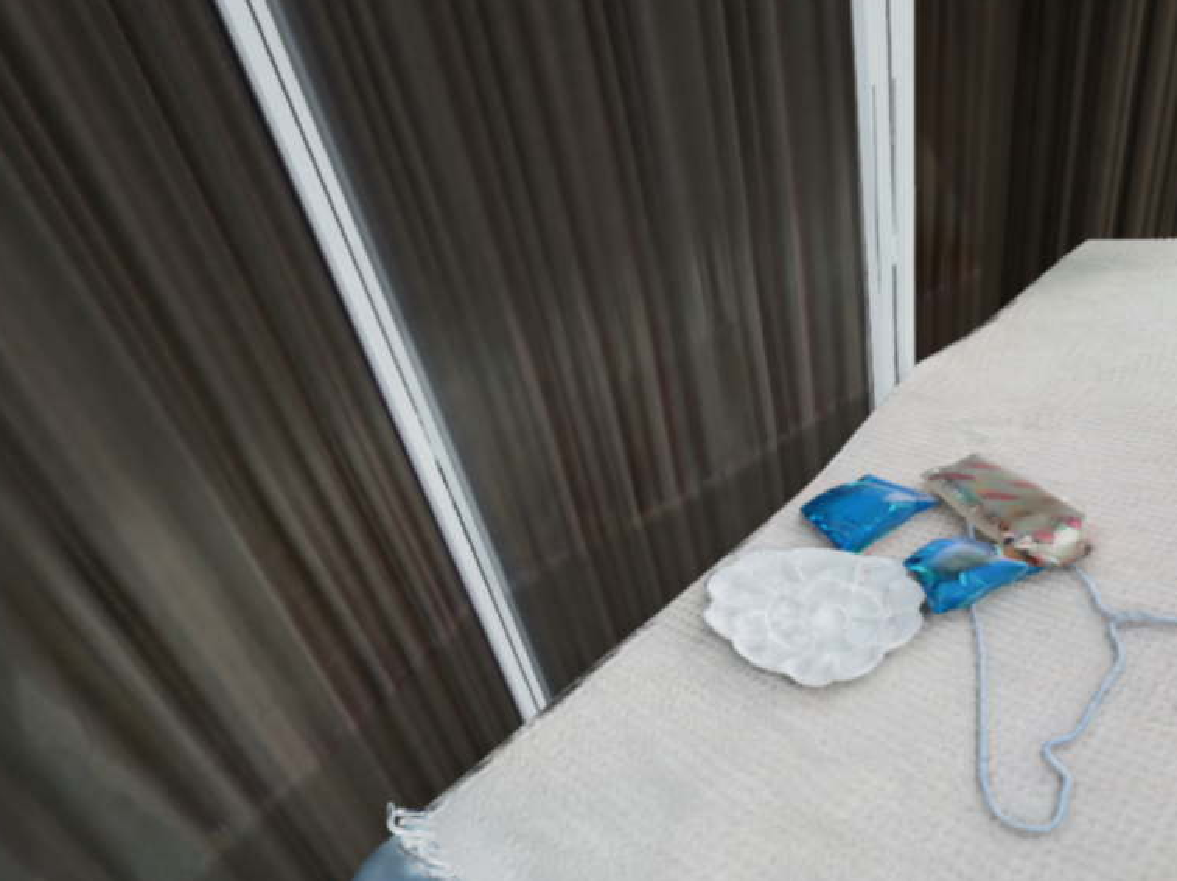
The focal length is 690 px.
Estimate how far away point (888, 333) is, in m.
0.891
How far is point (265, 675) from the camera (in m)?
0.700
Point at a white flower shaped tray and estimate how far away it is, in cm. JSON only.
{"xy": [877, 611], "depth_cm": 58.4}
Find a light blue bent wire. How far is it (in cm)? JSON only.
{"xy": [1067, 783], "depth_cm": 42.8}
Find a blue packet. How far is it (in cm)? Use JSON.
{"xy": [967, 577], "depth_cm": 56.7}
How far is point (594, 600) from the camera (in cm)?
104.1
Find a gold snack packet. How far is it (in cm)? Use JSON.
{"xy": [1042, 532], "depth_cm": 57.5}
